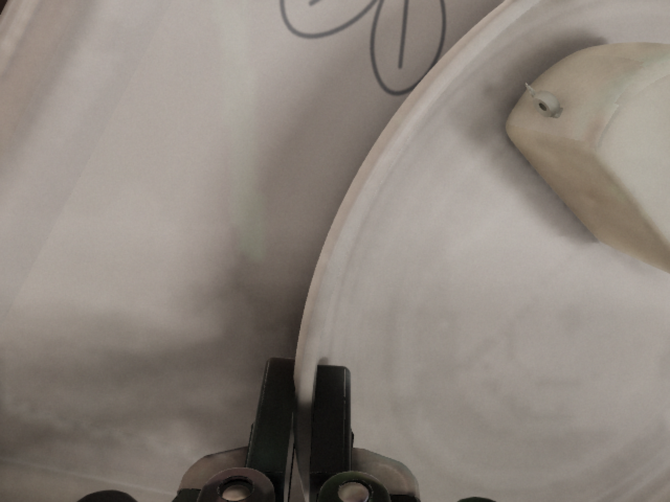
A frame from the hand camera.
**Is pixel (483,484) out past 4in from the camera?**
yes

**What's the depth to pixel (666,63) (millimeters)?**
128mm

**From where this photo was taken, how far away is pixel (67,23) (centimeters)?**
11.5cm

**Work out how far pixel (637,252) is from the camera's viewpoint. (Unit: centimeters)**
16.5cm

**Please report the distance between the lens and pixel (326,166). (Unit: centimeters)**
14.8cm

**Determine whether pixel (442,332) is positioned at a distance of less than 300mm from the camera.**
yes

